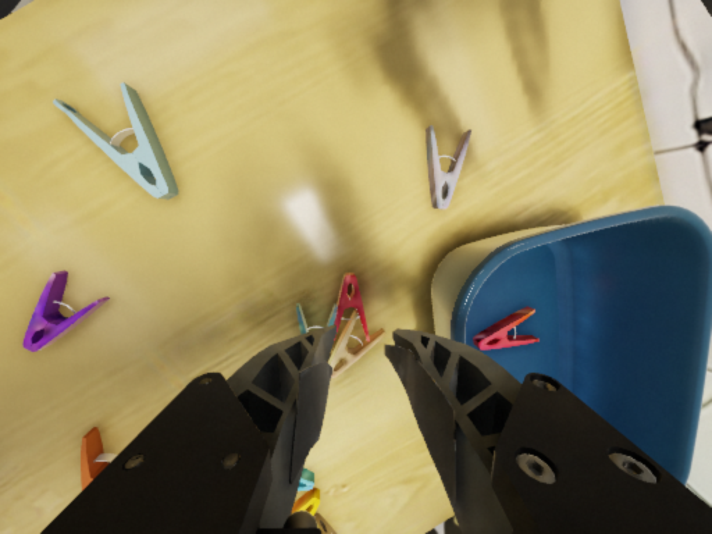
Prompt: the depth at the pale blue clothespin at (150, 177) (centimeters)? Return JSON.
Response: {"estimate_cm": 14.9}

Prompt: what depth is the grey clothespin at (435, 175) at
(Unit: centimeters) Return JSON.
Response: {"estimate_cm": 16.7}

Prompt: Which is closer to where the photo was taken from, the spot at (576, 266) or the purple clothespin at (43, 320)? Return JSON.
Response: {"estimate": "purple clothespin at (43, 320)"}

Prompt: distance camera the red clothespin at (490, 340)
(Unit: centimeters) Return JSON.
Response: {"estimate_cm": 19.8}

